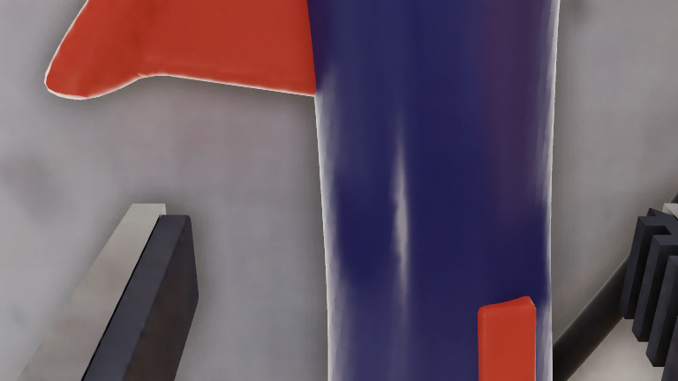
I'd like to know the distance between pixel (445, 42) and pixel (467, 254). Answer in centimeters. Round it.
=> 2 centimeters
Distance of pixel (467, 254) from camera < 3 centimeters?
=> no
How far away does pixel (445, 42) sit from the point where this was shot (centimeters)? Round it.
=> 6 centimeters
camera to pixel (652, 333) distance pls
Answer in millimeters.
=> 73 millimeters
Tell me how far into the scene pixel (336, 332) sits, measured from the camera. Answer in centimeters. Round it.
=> 7 centimeters
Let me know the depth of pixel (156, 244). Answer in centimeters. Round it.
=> 7 centimeters
